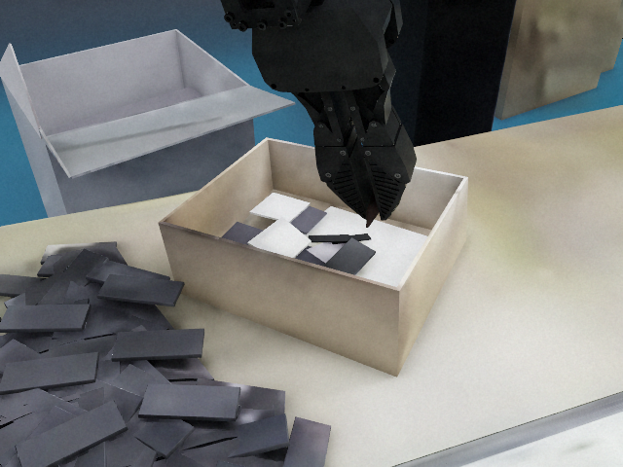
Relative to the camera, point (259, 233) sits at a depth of 56.7 cm.
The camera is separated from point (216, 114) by 112.0 cm.
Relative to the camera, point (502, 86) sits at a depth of 226.2 cm.
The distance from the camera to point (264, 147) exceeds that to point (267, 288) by 13.4 cm.
